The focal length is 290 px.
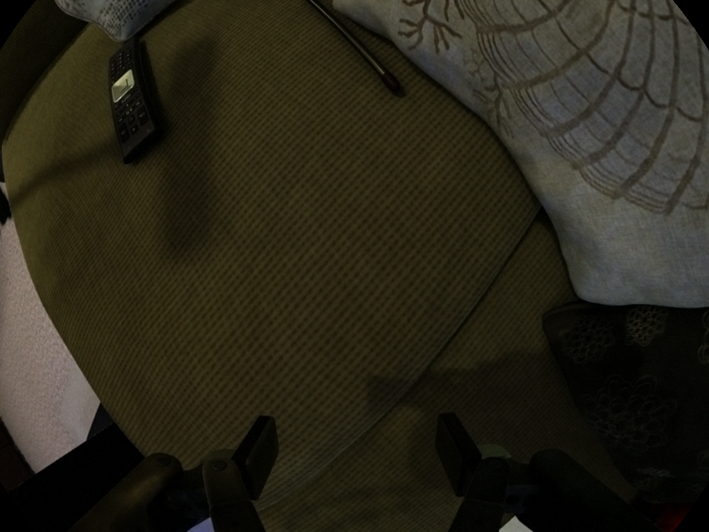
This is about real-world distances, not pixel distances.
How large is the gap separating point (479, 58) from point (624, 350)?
24.7cm

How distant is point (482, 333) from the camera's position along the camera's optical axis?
9.19 inches

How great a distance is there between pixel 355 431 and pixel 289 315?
10.8 centimetres

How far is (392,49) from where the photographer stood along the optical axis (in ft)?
0.692

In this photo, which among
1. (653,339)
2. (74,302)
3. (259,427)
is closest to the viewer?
(259,427)

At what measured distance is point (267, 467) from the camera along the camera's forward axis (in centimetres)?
9.3

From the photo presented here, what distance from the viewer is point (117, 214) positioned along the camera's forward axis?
0.223 metres

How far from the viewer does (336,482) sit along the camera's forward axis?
0.712 ft

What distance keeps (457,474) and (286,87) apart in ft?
0.946

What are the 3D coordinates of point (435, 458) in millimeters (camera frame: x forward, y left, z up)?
(225, -78, -185)

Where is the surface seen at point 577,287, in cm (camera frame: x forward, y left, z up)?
(19.9, -19.7, -1.9)

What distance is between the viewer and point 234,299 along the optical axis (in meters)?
0.208

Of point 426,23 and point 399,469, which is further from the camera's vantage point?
point 399,469

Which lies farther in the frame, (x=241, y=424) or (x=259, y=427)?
(x=241, y=424)

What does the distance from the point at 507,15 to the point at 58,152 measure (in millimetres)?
487

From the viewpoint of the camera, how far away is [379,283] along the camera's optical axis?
205 mm

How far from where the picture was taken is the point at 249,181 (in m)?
0.219

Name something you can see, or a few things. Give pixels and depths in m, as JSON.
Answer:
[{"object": "pen", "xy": [392, 86], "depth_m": 0.200}, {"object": "remote control", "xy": [137, 133], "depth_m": 0.203}]
